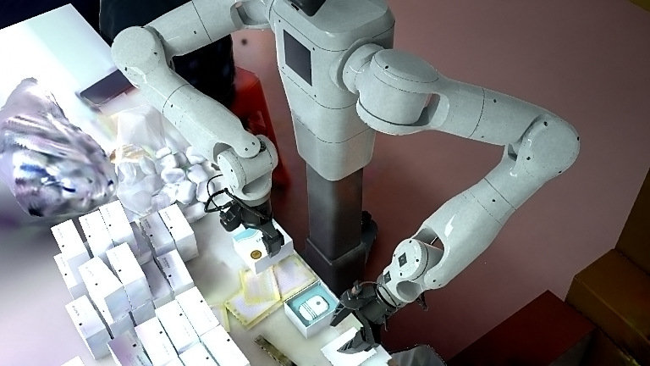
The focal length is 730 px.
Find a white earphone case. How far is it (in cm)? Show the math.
Position in the image: (322, 307)
Edge pixels: (303, 315), (325, 300)
Size in pixels = √((325 − 303)² + (315 − 300)²) = 27 px
Real size ≈ 5.8 cm
Depth = focal length × real size ÷ size in pixels = 730 × 5.8 ÷ 27 = 156.8 cm
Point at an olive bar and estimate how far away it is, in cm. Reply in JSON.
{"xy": [287, 362], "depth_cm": 152.9}
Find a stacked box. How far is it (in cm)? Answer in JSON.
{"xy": [195, 306], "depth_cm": 142.7}
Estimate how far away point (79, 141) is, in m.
1.86
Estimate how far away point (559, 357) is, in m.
1.87
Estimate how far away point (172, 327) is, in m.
1.40
